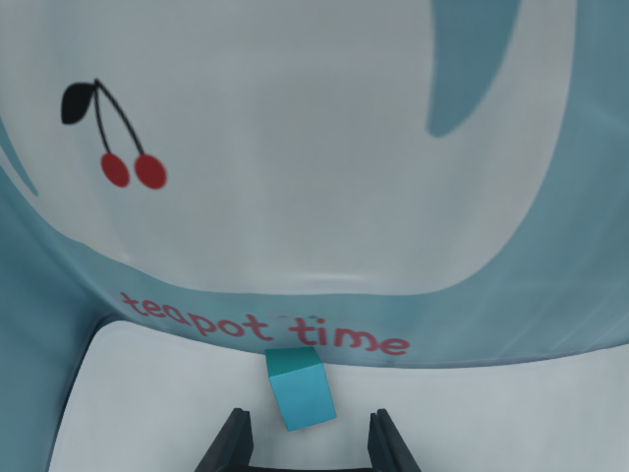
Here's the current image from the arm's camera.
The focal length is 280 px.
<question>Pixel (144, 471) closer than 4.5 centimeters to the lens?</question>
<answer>No</answer>
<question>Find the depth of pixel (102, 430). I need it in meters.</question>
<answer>0.119 meters</answer>
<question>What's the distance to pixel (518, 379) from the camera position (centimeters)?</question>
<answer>14.5 centimeters</answer>
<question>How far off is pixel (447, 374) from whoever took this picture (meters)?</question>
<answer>0.155 meters</answer>
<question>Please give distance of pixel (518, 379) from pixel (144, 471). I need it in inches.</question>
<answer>10.1 inches</answer>
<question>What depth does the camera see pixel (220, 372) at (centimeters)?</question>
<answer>15.9 centimeters</answer>
